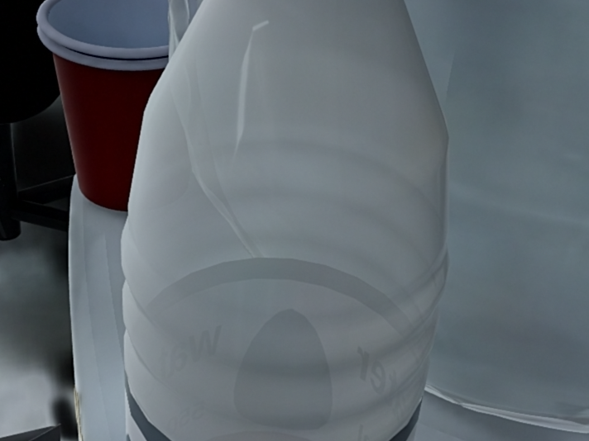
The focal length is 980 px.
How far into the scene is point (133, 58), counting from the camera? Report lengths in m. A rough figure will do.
Approximately 0.37 m.
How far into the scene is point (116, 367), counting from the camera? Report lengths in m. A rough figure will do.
Approximately 0.35 m.
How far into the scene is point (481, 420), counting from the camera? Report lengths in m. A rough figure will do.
Approximately 0.32 m.
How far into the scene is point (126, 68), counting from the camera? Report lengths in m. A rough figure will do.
Approximately 0.37 m.
